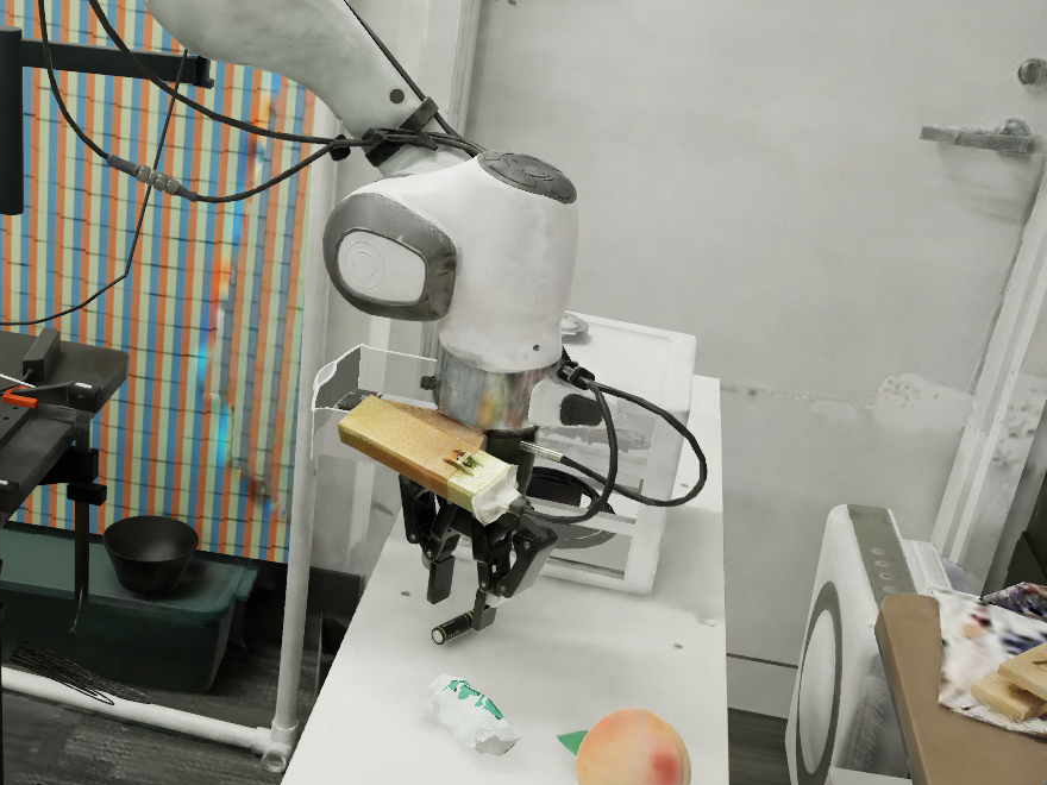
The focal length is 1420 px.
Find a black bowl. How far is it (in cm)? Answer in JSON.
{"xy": [144, 546], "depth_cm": 236.0}
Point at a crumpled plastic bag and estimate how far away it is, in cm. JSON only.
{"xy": [463, 714], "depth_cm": 99.2}
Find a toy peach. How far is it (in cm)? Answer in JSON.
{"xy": [644, 755], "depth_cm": 89.8}
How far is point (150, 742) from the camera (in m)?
2.270
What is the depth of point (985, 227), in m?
2.205
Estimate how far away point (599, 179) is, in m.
2.265
